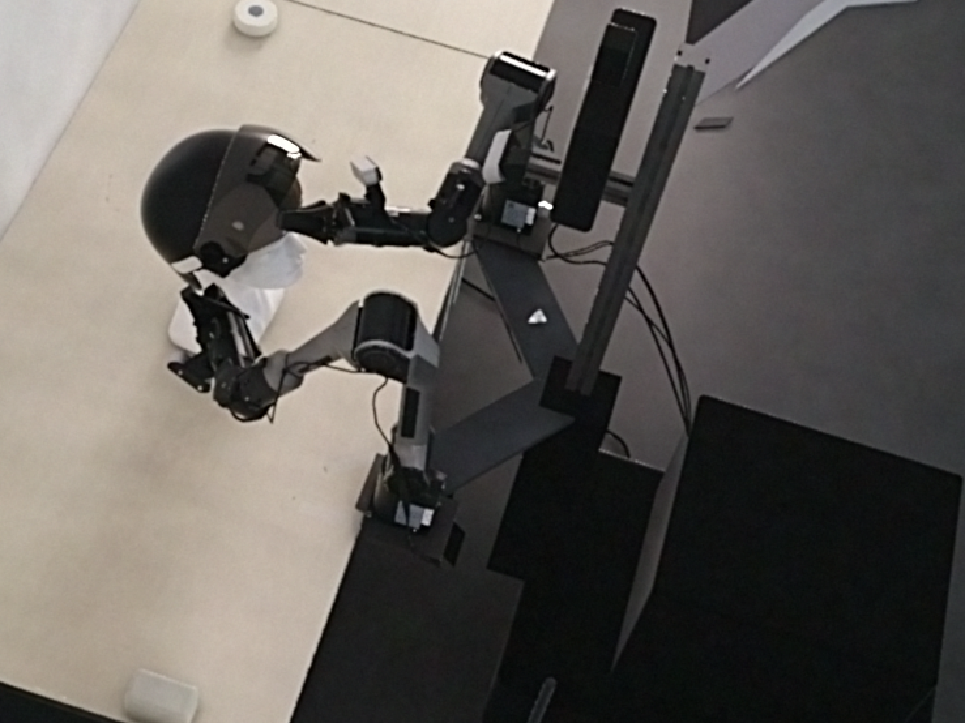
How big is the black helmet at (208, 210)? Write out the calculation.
Physical size ≈ 24.9 cm
Edge pixels: (161, 258), (286, 133)
Size in the image = sqrt((286 - 161)^2 + (258 - 133)^2) = 177 px
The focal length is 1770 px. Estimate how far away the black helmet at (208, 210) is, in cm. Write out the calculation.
Depth = focal length * physical size / size in the image = 1770 * 24.9 / 177 = 249.0 cm
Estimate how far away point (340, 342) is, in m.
2.220
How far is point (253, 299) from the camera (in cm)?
265.8
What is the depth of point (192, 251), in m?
2.438
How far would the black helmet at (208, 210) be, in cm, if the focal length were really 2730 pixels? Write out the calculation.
Depth = focal length * physical size / size in the image = 2730 * 24.9 / 177 = 384.1 cm
